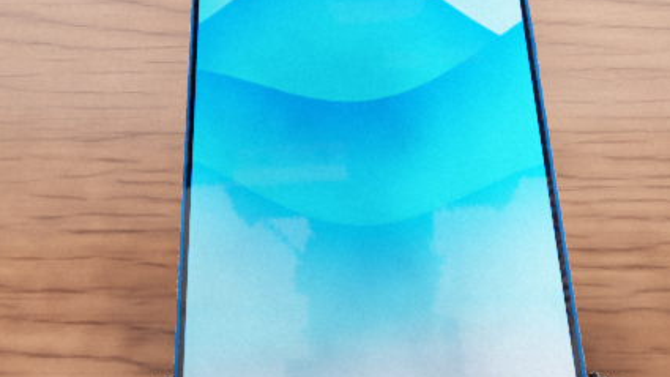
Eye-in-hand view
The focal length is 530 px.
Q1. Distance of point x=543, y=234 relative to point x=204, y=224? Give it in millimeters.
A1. 66 millimeters

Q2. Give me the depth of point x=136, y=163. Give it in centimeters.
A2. 20.1 centimeters

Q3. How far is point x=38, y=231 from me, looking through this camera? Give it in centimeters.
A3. 18.8 centimeters

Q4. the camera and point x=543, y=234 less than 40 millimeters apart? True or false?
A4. false

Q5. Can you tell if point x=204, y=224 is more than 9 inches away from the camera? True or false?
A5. false

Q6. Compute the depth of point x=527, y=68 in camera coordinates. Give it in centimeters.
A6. 11.3 centimeters

